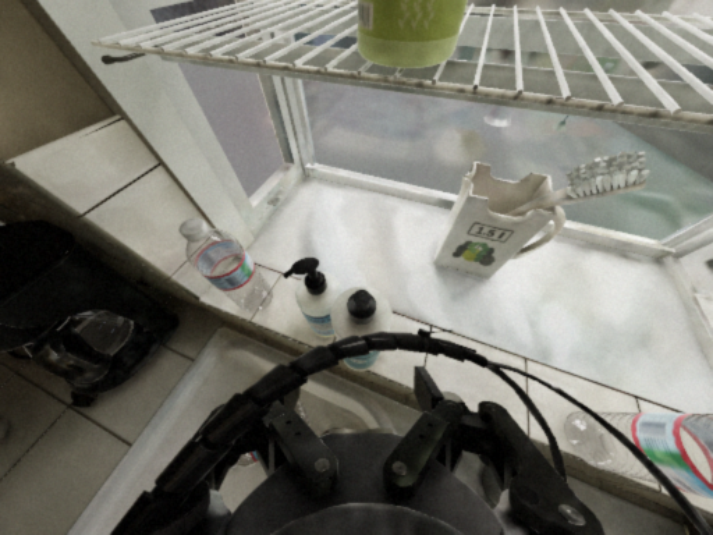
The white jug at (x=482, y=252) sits 38cm from the camera.
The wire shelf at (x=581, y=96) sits 16cm from the camera.
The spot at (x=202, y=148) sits 34cm from the camera.
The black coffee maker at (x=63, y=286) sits 29cm from the camera.
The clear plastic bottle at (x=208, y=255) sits 26cm from the camera.
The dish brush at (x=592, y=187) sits 24cm from the camera.
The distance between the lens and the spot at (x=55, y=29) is 19cm.
